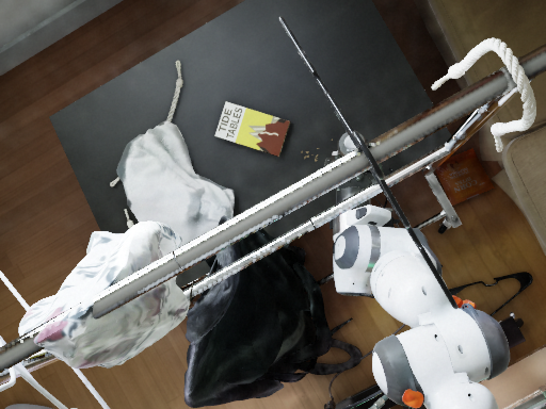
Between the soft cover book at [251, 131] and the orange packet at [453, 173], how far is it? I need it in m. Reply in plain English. Measured in 3D, the distance from the orange packet at [453, 173] to the soft cover book at [251, 131] is 0.70 meters.
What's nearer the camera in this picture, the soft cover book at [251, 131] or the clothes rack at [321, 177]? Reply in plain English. When the soft cover book at [251, 131] and the clothes rack at [321, 177] are compared by distance to the camera, the closer is the clothes rack.
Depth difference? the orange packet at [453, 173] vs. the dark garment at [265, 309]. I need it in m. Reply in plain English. From the viewpoint, the orange packet at [453, 173] is farther than the dark garment at [265, 309] by approximately 0.42 meters.
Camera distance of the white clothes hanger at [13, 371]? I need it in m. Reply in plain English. The distance from the camera to the white clothes hanger at [13, 371] comes out to 0.90 meters.
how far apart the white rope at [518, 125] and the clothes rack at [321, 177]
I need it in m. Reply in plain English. The white rope at [518, 125] and the clothes rack at [321, 177] sit about 0.22 meters from each other.
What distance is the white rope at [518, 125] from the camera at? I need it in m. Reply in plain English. Along the camera's viewing axis, the white rope at [518, 125] is 0.83 meters out.
